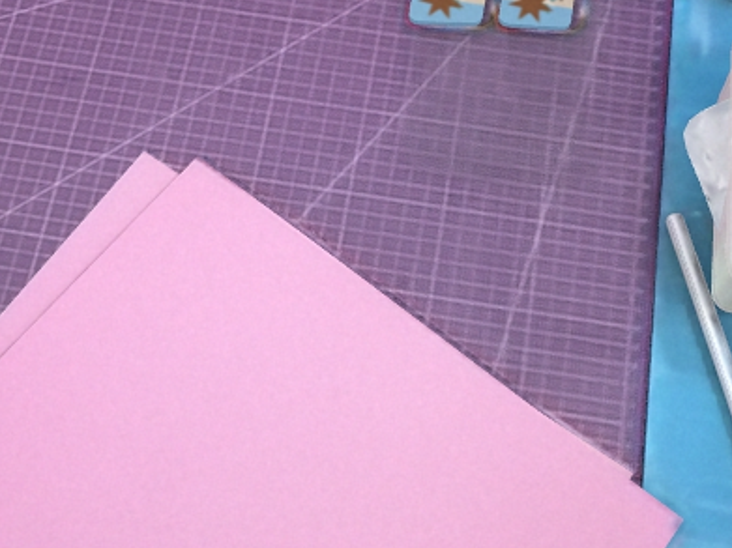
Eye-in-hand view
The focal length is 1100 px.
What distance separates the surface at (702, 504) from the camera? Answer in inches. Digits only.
20.4
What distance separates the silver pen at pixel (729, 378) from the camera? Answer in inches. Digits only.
20.8
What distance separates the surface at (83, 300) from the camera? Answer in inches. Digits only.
21.5
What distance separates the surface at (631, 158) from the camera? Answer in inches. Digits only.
23.0
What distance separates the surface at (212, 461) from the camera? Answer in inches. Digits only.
20.4
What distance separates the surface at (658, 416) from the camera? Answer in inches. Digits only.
21.0
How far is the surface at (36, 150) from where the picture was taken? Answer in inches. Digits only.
22.8
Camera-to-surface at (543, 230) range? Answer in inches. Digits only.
22.4
